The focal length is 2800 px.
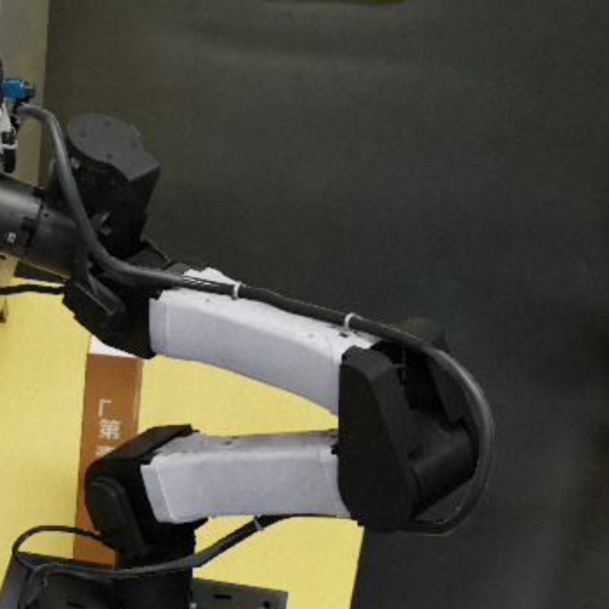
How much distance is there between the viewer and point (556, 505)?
3379 millimetres

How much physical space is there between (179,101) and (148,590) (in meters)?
0.96

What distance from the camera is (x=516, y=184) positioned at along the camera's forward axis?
9.987 feet

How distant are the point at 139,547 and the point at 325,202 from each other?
3.362ft

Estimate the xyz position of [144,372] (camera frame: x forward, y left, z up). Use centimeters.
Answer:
(276.8, 15.8, -6.7)

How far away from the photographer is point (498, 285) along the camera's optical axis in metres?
3.15

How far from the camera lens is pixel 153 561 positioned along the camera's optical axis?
83.61 inches

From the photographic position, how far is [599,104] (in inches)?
117.16

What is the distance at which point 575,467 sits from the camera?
11.012ft

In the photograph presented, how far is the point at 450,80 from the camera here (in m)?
2.97

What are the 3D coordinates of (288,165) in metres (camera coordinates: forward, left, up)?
(3.042, 0.017, 0.150)

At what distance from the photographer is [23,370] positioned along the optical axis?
9.011ft

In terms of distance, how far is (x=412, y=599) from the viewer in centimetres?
341.3

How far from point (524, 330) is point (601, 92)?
34.6cm

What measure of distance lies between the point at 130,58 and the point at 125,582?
3.096 ft

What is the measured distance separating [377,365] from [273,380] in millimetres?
104

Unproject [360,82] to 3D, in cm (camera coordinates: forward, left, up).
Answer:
(297.7, -5.9, 23.5)

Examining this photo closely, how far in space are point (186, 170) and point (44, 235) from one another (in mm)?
986
